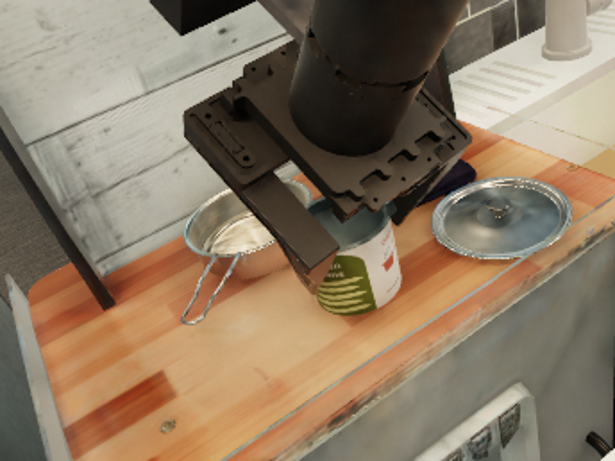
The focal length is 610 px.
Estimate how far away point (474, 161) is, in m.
0.496
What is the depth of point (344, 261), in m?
0.356
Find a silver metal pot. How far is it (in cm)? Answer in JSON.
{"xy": [235, 229], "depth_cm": 49.5}
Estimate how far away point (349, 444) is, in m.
0.369
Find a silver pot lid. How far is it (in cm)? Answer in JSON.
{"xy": [492, 227], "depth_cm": 41.5}
